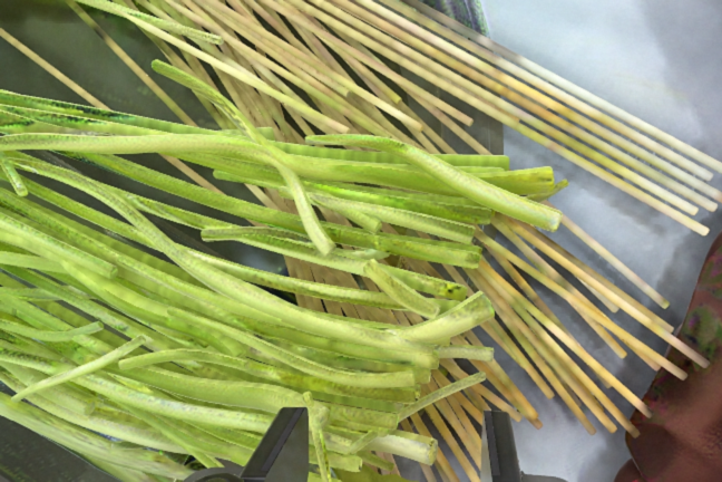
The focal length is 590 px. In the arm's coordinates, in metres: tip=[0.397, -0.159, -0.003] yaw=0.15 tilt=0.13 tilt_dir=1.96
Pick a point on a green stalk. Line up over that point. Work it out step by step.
Green stalk: pixel (120, 295)
Where the gripper would land: (410, 395)
Error right in the image ≈ -0.104 m
Error up in the image ≈ 0.031 m
Image right, in the arm's axes = (cos(yaw), sin(yaw)) = (cos(0.15), sin(0.15)) = (0.989, 0.149)
Image up, in the arm's axes = (-sin(yaw), cos(yaw)) = (-0.149, 0.989)
Move = error right * image right + error up * image up = -0.104 * (0.989, 0.149) + 0.031 * (-0.149, 0.989) = (-0.107, 0.015) m
Target = tip + move = (0.397, -0.159) + (-0.107, 0.015) = (0.290, -0.144) m
Distance to move = sqrt((-0.107)^2 + 0.015^2) = 0.108 m
Lined up before the move (within 0.02 m)? 0.108 >= 0.02, so no
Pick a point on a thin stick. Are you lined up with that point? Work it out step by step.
Thin stick: pixel (524, 61)
Where the gripper would land: (410, 395)
Error right in the image ≈ 0.039 m
Error up in the image ≈ 0.123 m
Image right, in the arm's axes = (cos(yaw), sin(yaw)) = (cos(0.15), sin(0.15)) = (0.989, 0.149)
Image up, in the arm's axes = (-sin(yaw), cos(yaw)) = (-0.149, 0.989)
Move = error right * image right + error up * image up = 0.039 * (0.989, 0.149) + 0.123 * (-0.149, 0.989) = (0.020, 0.127) m
Target = tip + move = (0.397, -0.159) + (0.020, 0.127) = (0.417, -0.032) m
Distance to move = sqrt(0.020^2 + 0.127^2) = 0.129 m
Lined up (within 0.02 m)? 0.129 >= 0.02, so no
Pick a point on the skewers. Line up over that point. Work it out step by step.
Skewers: pixel (237, 52)
Where the gripper would land: (410, 395)
Error right in the image ≈ -0.088 m
Error up in the image ≈ 0.135 m
Image right, in the arm's axes = (cos(yaw), sin(yaw)) = (cos(0.15), sin(0.15)) = (0.989, 0.149)
Image up, in the arm's axes = (-sin(yaw), cos(yaw)) = (-0.149, 0.989)
Move = error right * image right + error up * image up = -0.088 * (0.989, 0.149) + 0.135 * (-0.149, 0.989) = (-0.107, 0.120) m
Target = tip + move = (0.397, -0.159) + (-0.107, 0.120) = (0.290, -0.039) m
Distance to move = sqrt((-0.107)^2 + 0.120^2) = 0.161 m
Lined up before the move (within 0.02 m)? 0.161 >= 0.02, so no
